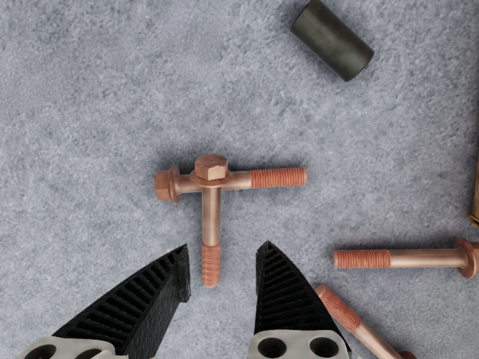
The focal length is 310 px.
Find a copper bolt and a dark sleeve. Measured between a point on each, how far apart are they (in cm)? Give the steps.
Copper bolt: pixel (209, 167), depth ≈ 13.4 cm
Dark sleeve: pixel (322, 33), depth ≈ 13.1 cm
Gap in the image plane ≈ 7.5 cm
Depth gap = 13.4 − 13.1 = 0.3 cm
Total distance = √(gap in the image plane² + depth gap²) = √(7.5² + 0.3²) = 7.5 cm
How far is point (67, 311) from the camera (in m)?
0.182
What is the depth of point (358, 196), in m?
0.164
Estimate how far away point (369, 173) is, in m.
0.162
